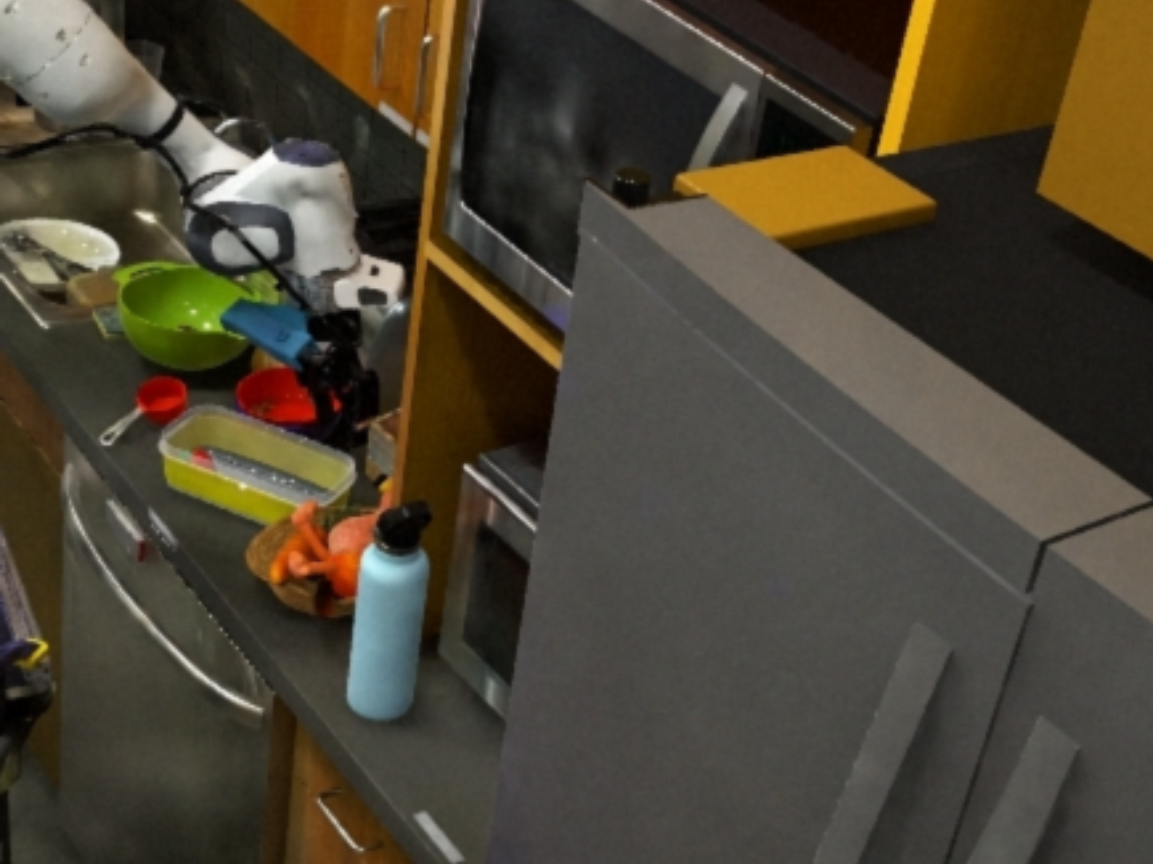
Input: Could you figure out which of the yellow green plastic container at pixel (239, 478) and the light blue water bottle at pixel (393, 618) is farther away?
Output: The yellow green plastic container.
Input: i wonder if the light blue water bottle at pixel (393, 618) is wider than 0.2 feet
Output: Yes.
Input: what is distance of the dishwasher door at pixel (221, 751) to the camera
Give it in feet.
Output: About 7.7 feet.
